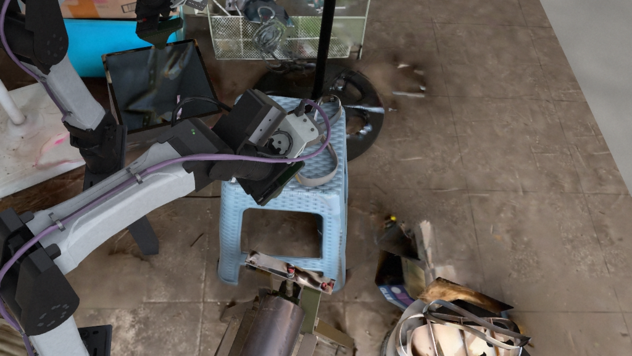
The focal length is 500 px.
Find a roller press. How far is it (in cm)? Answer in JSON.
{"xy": [263, 332], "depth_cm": 89.7}
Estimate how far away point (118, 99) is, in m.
1.730
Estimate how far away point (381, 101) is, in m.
1.825
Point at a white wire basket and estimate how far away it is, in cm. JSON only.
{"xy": [236, 45], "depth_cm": 188.2}
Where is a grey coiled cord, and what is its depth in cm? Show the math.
Pixel: (273, 38)
Endpoints: (262, 6), (278, 73)
Size in pixels = √((278 − 262)² + (73 − 6)²) = 69 px
True size ≈ 23.4 cm
Depth = focal length × true size / size in pixels = 500 × 23.4 / 69 = 169.6 cm
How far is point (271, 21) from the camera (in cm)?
166.1
